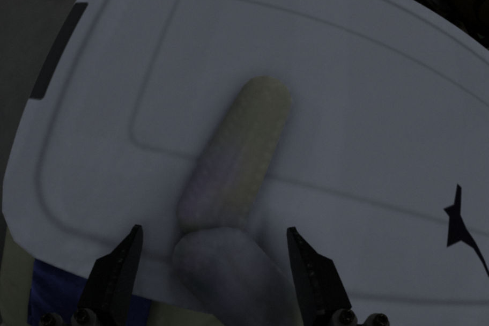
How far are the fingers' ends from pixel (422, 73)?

0.239 m.

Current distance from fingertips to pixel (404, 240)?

0.153 m.

